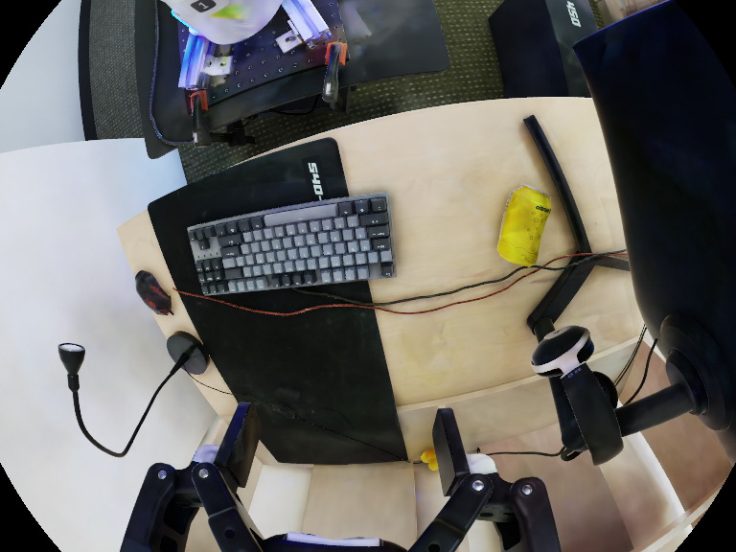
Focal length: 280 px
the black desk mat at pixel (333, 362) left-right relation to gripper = left
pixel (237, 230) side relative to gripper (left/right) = left
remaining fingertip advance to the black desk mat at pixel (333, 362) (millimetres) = 347
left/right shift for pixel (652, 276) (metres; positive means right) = 0.358
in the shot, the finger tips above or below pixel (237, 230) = below
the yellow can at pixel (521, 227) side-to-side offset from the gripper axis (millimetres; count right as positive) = 240
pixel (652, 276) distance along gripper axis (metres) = 0.107
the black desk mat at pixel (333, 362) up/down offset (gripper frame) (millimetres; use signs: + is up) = -266
